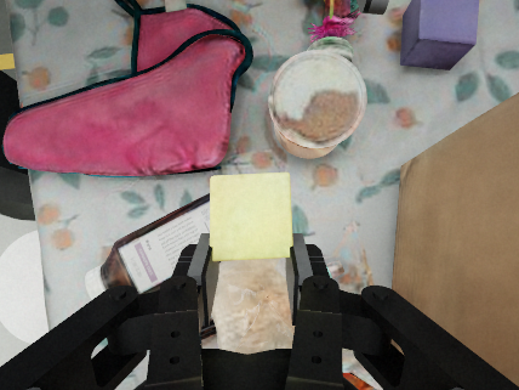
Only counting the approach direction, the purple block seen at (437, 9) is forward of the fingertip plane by 227 mm.
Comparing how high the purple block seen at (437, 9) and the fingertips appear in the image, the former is higher.
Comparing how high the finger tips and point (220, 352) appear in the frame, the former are higher.
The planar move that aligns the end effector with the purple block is 155 mm to the right and 114 mm up.
